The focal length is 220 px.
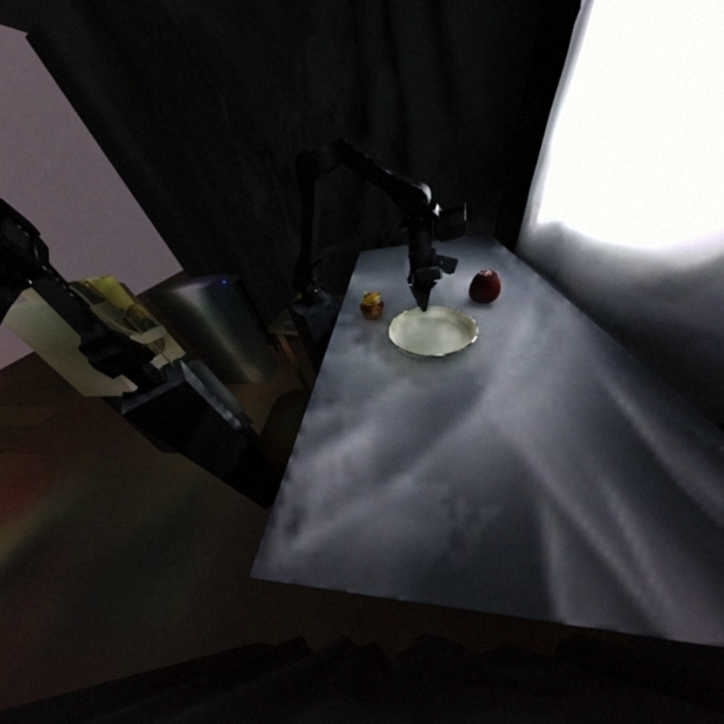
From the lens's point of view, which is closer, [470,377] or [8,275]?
[8,275]

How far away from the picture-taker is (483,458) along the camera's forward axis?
31.7 centimetres

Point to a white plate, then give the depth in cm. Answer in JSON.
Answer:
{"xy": [419, 327], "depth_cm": 56.6}

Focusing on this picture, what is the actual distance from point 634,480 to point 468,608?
252 millimetres

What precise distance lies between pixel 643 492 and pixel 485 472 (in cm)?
16.8

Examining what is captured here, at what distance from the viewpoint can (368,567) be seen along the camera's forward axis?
0.25 m

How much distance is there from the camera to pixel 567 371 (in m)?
0.40

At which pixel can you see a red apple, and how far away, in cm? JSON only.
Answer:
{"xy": [480, 290], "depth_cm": 57.1}

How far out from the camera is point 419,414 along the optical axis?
1.269 ft

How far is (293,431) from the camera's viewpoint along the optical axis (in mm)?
1022

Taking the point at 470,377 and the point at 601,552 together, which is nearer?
the point at 601,552

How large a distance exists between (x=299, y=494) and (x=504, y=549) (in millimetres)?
259

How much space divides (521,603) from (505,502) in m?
0.09

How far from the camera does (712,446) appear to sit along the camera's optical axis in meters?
0.28

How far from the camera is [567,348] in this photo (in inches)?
17.39

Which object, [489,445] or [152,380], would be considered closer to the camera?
[489,445]

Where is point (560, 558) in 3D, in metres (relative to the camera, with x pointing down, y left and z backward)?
(0.205, -0.207, -0.234)

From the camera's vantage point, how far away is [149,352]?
1.802 feet

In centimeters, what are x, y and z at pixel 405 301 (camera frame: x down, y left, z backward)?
(-18.6, -13.4, -68.5)
